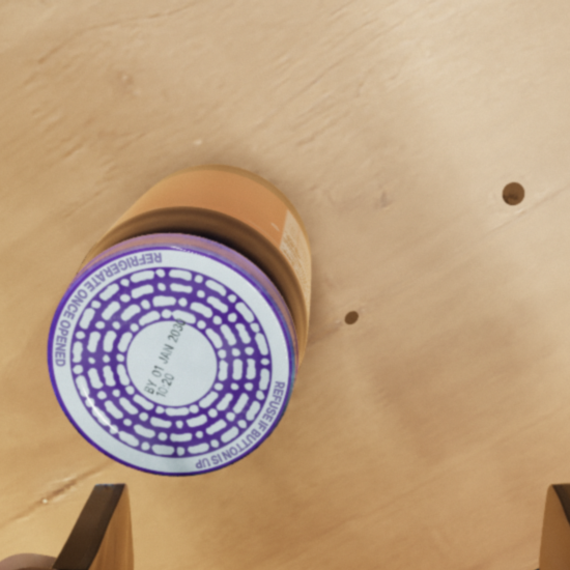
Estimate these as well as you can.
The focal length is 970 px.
Should the jaws be shifted right to match up with point (402, 196)? Reply YES or NO. YES
How far does the TCP still need to travel forward to reach the level of point (402, 196) (mm)? Spell it out. one hundred eighty-three millimetres
To aim at point (402, 196), must I shift up or down in what my camera sees? up
